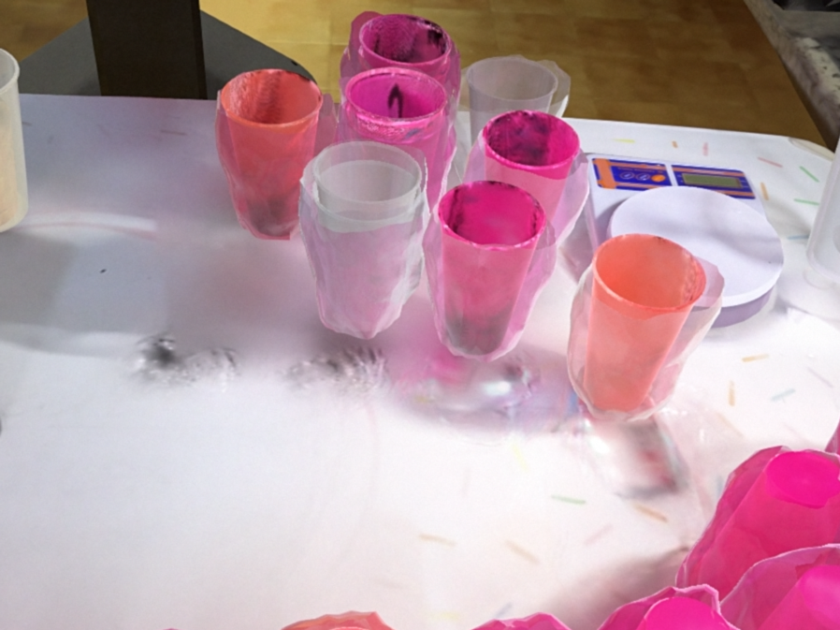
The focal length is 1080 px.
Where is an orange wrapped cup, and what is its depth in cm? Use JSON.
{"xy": [649, 302], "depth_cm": 75.8}
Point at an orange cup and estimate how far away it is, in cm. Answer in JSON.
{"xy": [264, 109], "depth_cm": 84.6}
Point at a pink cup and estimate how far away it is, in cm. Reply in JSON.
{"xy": [495, 236], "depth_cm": 78.3}
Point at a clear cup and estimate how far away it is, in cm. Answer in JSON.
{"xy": [381, 182], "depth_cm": 76.9}
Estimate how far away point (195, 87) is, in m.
1.298
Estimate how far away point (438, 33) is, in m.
0.875
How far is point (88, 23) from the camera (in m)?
1.555
